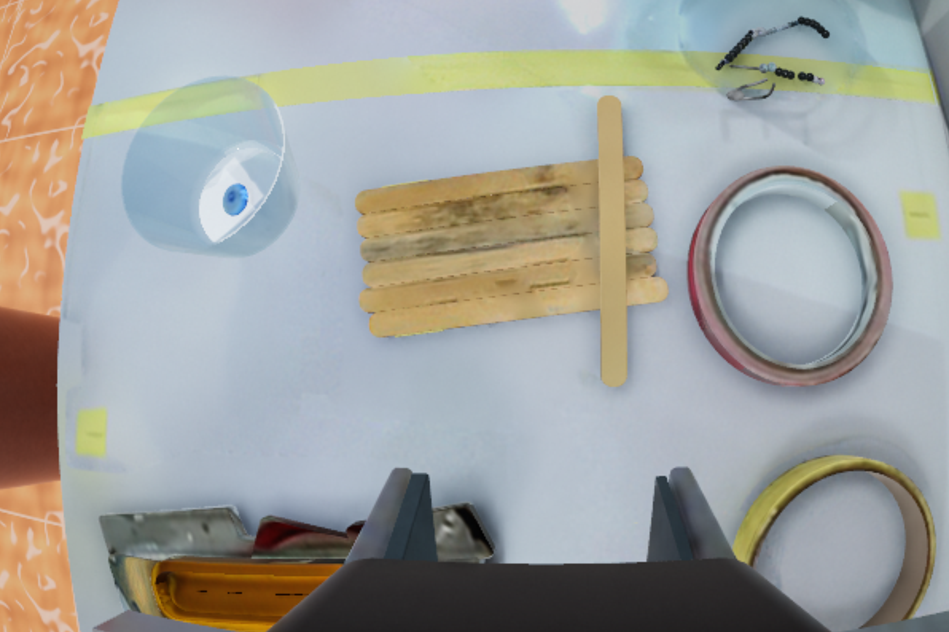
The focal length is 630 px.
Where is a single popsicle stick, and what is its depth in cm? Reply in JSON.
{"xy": [617, 354], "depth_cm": 22.8}
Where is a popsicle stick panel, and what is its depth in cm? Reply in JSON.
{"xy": [542, 252], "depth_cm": 23.4}
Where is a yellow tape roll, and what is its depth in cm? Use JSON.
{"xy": [745, 548], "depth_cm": 21.0}
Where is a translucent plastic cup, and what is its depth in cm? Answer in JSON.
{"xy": [179, 169], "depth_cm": 22.4}
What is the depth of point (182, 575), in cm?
20.5
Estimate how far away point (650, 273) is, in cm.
23.3
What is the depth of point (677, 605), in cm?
2.4
